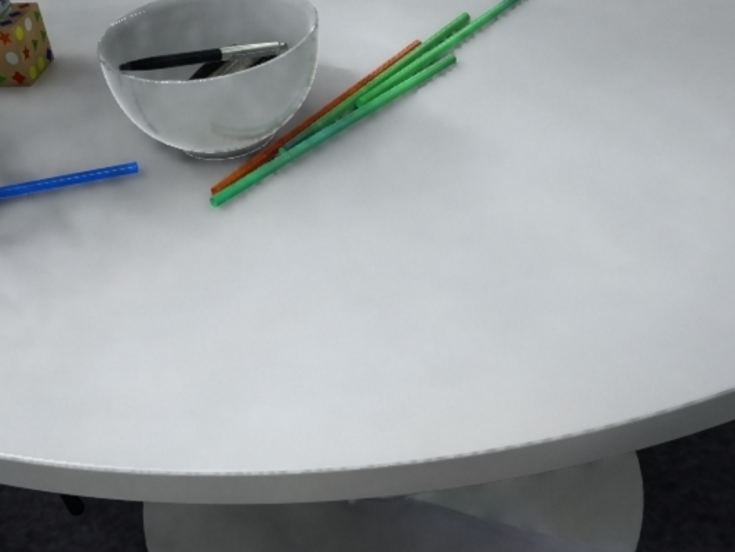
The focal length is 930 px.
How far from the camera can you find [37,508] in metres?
1.351

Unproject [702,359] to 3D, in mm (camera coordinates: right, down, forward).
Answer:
(164, 41, 464)

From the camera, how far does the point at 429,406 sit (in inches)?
17.84

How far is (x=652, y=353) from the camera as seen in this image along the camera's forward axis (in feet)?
1.542

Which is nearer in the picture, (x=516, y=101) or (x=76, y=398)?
(x=76, y=398)

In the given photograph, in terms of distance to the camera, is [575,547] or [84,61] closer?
[84,61]

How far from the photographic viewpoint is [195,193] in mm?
623

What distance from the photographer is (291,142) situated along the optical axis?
0.650 m

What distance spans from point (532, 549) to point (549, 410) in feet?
2.766

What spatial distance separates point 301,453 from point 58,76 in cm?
49.8

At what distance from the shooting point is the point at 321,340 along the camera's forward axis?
0.497m

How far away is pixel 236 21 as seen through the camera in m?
0.700

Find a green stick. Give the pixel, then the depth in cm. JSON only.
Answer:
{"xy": [470, 28], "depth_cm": 77.4}

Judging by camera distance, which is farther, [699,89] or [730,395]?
[699,89]

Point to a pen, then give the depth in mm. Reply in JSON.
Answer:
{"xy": [218, 55], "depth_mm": 645}

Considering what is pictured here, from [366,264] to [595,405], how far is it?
0.534 ft

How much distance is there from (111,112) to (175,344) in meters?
0.297

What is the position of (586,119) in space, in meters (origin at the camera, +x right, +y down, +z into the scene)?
(0.152, -0.109, 0.655)

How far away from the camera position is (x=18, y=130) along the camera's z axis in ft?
2.358
